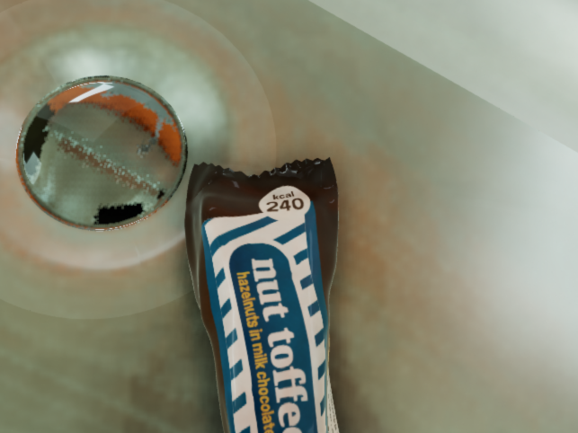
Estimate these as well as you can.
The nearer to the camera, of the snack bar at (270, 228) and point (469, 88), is the snack bar at (270, 228).
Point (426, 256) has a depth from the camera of seven inches.
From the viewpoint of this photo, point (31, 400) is six inches away.
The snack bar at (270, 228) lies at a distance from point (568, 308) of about three inches.
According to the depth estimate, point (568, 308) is seven inches from the camera.
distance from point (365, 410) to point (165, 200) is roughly three inches
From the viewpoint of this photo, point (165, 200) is seven inches away.
